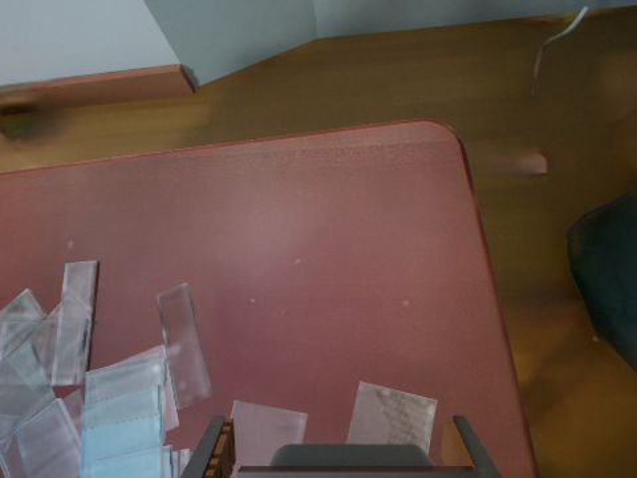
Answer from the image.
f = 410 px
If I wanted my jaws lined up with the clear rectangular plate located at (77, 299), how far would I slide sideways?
18.1 cm left
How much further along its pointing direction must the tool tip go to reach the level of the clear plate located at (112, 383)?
12.0 cm
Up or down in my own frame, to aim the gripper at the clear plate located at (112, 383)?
Down
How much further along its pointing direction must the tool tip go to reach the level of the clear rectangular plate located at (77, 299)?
15.5 cm
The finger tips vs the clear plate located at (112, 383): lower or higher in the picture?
Lower
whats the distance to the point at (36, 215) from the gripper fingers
30.8 cm
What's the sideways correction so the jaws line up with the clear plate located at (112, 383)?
14.3 cm left
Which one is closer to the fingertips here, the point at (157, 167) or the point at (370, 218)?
The point at (370, 218)
